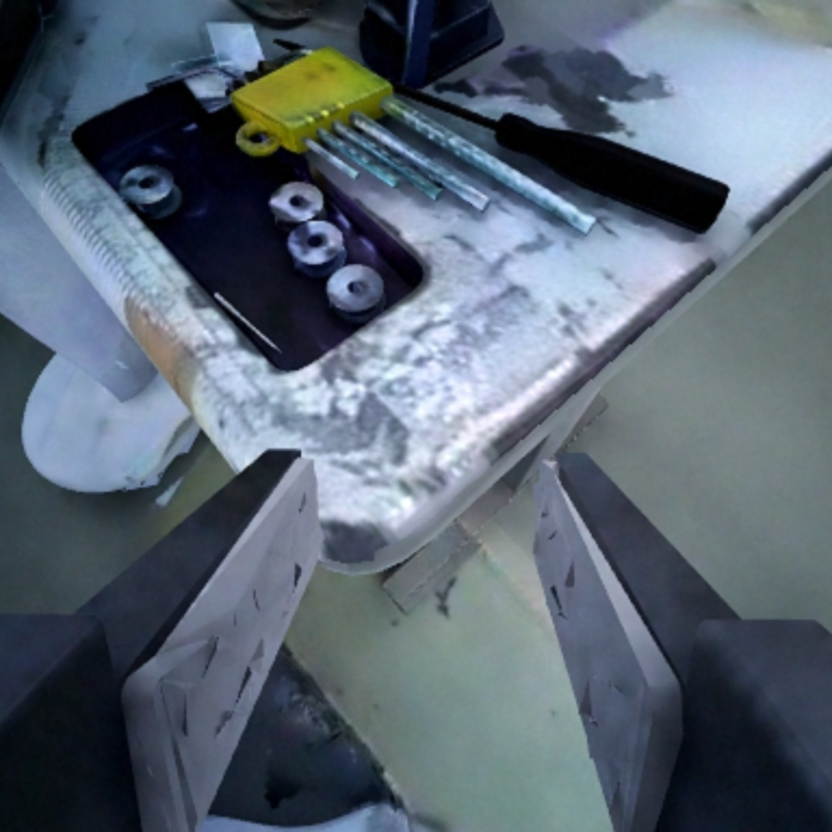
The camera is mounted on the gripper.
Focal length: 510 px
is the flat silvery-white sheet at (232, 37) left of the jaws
yes
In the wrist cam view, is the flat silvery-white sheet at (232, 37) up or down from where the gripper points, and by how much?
up 13.4 centimeters
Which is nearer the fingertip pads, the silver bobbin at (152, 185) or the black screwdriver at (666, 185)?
the black screwdriver
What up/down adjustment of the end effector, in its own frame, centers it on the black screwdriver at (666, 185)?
up 6.1 centimeters
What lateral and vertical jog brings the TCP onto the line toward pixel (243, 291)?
left 7.9 centimeters, up 2.1 centimeters
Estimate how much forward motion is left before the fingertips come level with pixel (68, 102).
18.9 centimeters
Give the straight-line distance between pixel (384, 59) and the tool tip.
24.5 centimeters
